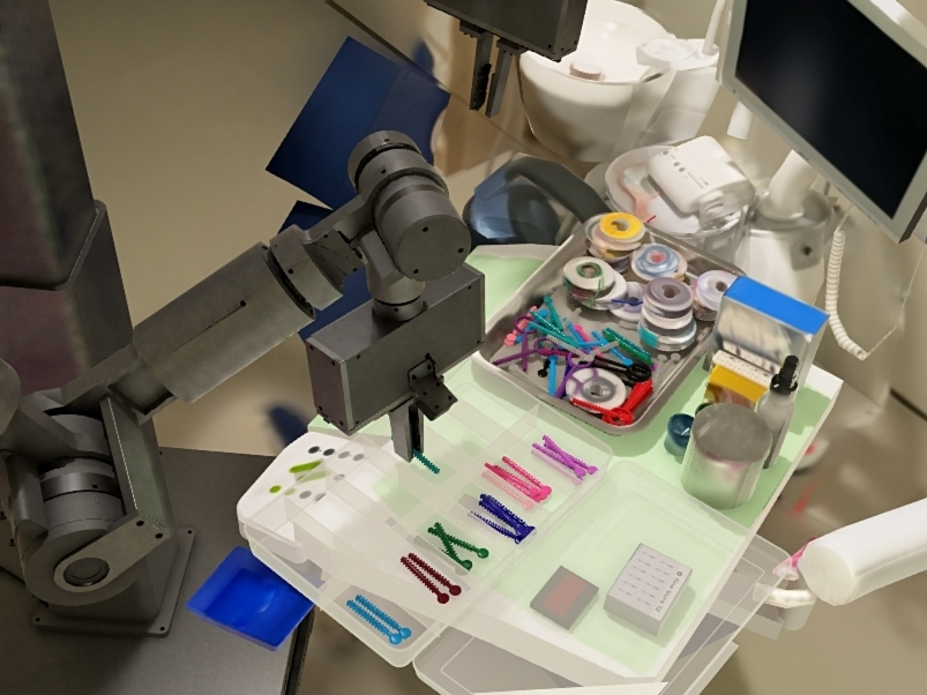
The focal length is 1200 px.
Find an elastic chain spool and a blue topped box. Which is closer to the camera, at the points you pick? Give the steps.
Elastic chain spool: at (627, 228), depth ≈ 135.4 cm
Blue topped box: at (761, 338), depth ≈ 121.8 cm
Compare the depths: 121.8 < 135.4
Closer to the camera: blue topped box
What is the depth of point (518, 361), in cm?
125.9
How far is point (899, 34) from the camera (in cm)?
140.0
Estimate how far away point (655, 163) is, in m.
1.912
